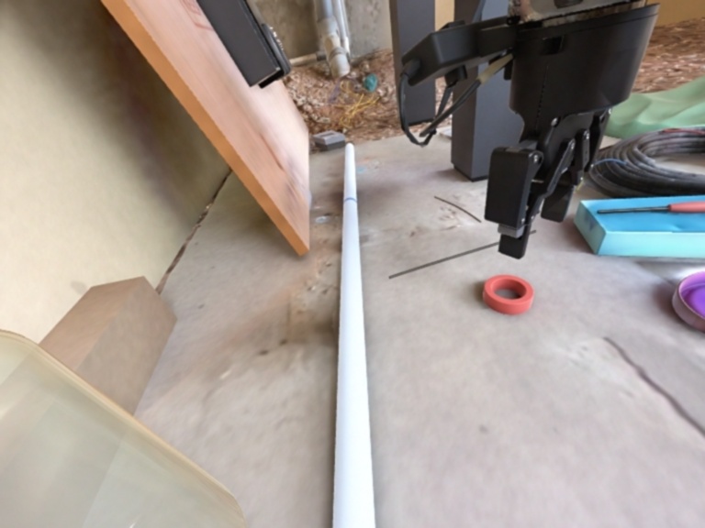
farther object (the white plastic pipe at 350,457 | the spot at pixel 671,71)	spot at pixel 671,71
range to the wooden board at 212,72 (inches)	15
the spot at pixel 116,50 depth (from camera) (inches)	21
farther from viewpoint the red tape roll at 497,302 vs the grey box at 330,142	grey box
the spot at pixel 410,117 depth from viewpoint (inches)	40
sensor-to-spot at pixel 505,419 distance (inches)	9
